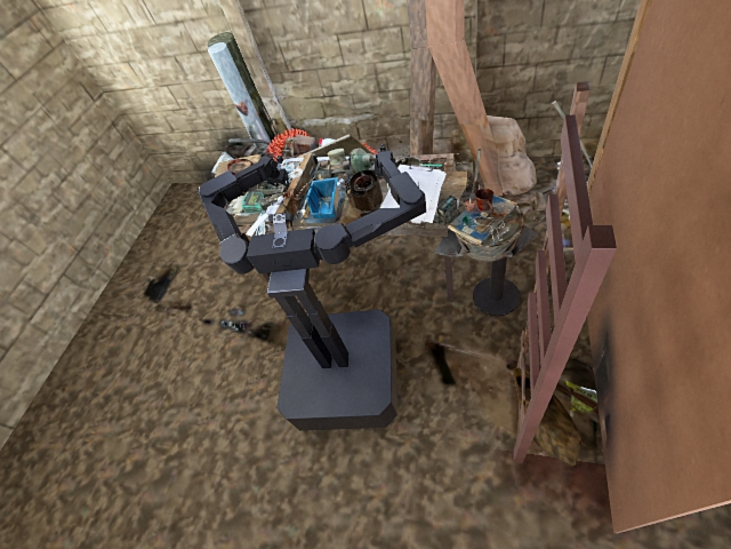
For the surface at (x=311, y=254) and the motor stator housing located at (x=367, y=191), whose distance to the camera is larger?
the motor stator housing located at (x=367, y=191)

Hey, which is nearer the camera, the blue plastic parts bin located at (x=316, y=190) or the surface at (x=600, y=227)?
the surface at (x=600, y=227)

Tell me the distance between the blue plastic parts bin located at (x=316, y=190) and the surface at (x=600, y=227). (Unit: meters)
~1.71 metres

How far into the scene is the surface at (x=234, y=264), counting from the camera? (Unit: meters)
~1.64 metres

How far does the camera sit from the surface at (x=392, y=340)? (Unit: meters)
~2.32 metres

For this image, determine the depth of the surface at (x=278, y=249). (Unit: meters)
~1.60 metres

